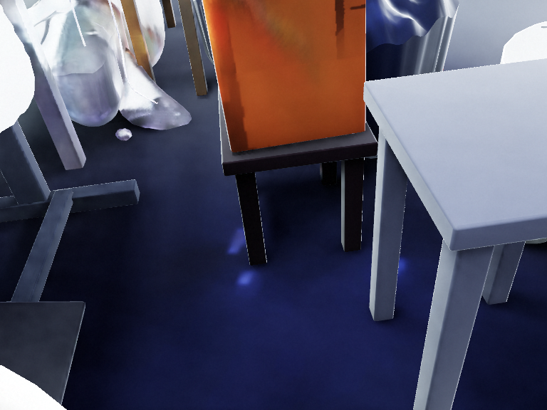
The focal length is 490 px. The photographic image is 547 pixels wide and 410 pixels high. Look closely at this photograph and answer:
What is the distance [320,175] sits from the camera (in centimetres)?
124.3

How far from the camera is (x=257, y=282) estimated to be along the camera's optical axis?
976 millimetres

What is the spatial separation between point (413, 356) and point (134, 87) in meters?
1.142

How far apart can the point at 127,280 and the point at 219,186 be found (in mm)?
347

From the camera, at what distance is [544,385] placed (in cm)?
75.7

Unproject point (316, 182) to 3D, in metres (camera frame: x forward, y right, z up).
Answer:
(1.221, 0.107, 0.056)

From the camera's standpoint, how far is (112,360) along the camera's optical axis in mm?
861

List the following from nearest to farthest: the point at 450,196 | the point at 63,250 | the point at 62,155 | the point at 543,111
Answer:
the point at 450,196 → the point at 543,111 → the point at 63,250 → the point at 62,155

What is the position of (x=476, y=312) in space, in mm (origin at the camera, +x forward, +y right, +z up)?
(514, 212, -112)

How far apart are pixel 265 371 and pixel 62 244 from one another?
58.7 centimetres

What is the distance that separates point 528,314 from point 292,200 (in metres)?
0.548

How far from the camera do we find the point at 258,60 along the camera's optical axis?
2.453ft

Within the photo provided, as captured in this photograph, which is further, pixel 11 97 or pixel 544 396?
pixel 544 396

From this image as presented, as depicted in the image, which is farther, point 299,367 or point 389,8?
point 389,8

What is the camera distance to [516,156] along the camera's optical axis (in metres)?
0.482

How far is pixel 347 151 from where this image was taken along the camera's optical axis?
0.843 m

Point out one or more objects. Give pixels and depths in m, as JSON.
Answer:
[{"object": "low stool", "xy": [240, 166], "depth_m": 0.837}, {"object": "square stool", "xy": [462, 137], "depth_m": 0.518}]

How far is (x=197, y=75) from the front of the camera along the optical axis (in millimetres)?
1599
